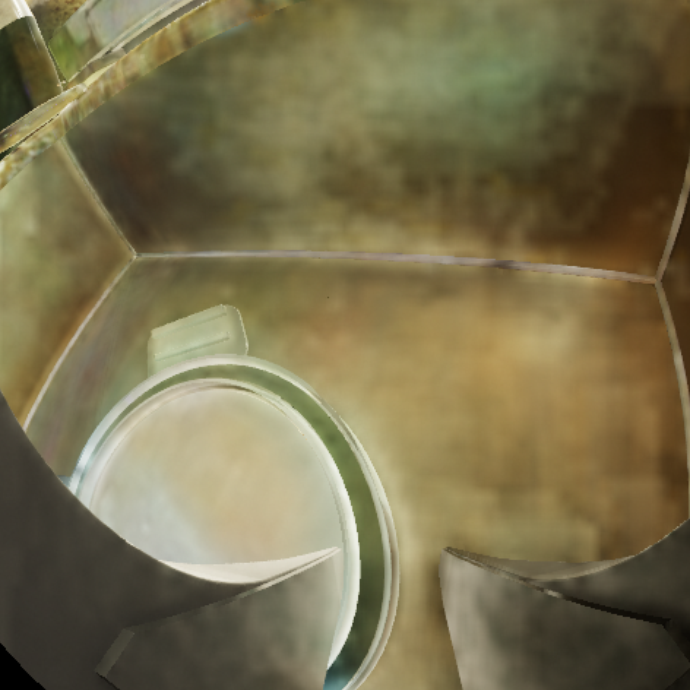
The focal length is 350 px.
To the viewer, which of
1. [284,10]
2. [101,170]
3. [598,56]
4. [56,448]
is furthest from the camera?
[101,170]

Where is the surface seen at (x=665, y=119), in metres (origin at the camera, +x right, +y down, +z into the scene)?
(0.112, -0.079, 0.067)

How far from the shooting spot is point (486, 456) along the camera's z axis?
0.353 feet

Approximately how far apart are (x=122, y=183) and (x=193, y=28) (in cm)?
14.0

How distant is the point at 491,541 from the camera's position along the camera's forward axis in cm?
9.1

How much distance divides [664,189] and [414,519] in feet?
0.519

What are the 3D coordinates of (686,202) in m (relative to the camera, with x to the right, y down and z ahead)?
(0.136, -0.055, 0.083)

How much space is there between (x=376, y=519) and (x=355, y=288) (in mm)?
109

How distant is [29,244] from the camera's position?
0.601 ft

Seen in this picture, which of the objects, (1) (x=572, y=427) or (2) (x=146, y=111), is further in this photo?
(2) (x=146, y=111)

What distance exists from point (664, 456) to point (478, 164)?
13.4 cm

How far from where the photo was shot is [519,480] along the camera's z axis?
9.9 cm

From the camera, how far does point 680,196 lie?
0.277ft

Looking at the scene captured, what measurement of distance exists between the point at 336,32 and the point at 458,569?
6.71 inches

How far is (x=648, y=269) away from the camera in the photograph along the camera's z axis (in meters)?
0.118

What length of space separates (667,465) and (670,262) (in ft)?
0.299

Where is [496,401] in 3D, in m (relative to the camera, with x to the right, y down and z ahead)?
(0.054, 0.021, 0.118)

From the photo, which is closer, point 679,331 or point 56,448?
point 679,331

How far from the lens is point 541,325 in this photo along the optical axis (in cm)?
12.9

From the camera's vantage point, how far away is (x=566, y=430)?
0.103 meters

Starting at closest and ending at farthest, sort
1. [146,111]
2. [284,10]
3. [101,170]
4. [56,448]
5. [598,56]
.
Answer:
[598,56]
[284,10]
[146,111]
[56,448]
[101,170]

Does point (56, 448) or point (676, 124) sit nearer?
point (676, 124)

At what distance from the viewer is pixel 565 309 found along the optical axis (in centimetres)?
12.9
